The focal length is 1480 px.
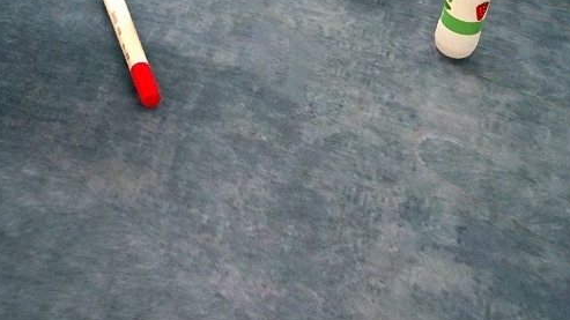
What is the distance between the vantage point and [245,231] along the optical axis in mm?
1043

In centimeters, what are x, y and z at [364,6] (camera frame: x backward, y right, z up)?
(-128.5, 6.9, 13.3)

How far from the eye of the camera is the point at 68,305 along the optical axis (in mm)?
957

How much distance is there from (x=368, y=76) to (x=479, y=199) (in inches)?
6.04

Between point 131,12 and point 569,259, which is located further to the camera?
point 131,12

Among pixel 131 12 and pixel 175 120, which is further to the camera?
pixel 131 12

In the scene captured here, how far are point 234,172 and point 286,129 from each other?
7.0 centimetres

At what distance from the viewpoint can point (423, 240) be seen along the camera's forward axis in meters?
1.074

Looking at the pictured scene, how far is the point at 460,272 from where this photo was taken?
3.467 feet

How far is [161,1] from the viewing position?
1230 millimetres

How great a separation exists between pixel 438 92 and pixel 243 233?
255 mm

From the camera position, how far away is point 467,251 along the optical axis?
1.075 metres

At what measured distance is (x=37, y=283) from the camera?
96.6 centimetres

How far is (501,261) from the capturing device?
1.074 m

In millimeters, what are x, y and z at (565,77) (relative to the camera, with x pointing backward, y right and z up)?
(-1265, 239, 70)

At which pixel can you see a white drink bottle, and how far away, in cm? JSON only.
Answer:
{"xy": [463, 17], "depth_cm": 122.2}

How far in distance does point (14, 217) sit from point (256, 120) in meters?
0.220

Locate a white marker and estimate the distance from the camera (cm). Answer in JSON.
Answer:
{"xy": [133, 47], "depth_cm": 114.9}

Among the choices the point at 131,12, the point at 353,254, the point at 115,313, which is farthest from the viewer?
the point at 131,12
